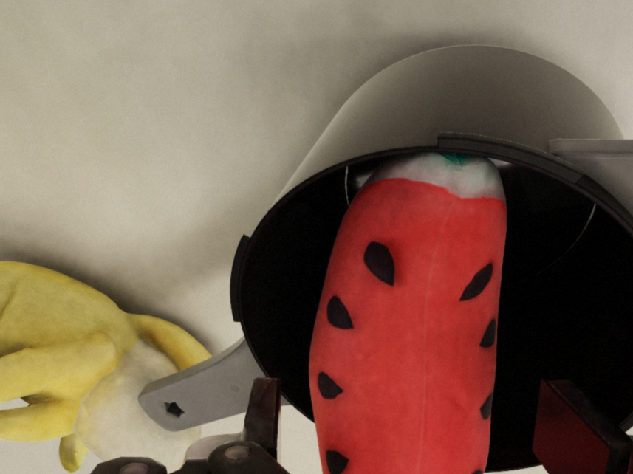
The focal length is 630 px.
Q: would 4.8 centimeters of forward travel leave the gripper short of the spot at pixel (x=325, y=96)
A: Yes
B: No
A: A
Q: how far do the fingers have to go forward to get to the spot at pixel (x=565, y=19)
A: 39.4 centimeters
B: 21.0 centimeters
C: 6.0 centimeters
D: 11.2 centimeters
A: C
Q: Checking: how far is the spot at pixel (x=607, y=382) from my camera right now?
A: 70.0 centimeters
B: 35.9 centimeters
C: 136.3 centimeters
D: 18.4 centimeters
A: D
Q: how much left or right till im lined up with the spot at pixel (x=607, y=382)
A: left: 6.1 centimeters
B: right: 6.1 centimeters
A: B
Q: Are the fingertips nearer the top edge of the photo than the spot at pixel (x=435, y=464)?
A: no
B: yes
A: B
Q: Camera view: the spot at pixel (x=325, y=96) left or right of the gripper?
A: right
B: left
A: B
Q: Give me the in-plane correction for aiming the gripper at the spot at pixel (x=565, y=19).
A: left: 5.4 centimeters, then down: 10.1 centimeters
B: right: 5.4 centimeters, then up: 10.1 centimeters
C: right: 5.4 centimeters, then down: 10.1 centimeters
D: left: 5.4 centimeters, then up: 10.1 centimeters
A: B
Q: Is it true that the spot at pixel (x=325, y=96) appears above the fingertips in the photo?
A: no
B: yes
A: B
